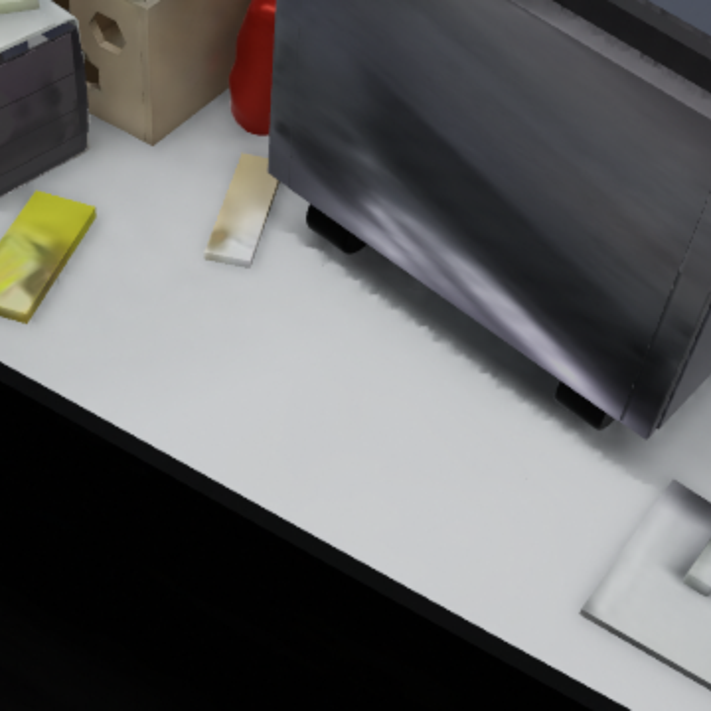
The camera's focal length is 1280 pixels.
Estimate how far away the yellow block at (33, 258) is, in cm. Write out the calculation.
Physical size ≈ 5.5 cm
Edge pixels: (2, 238), (59, 275)
Size in the image = √((59 - 2)² + (275 - 238)²) = 68 px
Distance = focal length · physical size / size in the image = 1280 · 5.5 / 68 = 103.5 cm
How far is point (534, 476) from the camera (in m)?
0.947
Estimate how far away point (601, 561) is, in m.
0.908
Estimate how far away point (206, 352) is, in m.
0.975
